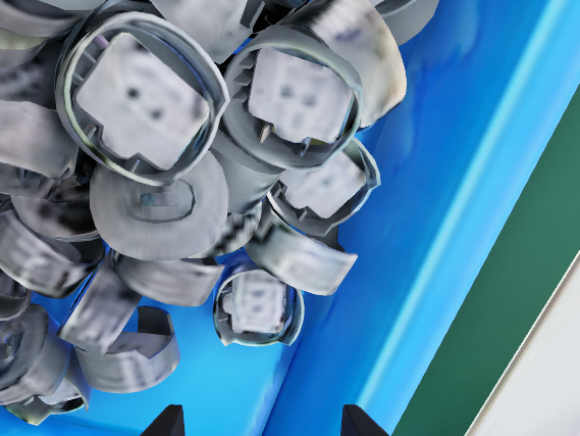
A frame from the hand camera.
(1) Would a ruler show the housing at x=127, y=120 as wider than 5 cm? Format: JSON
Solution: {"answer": false}
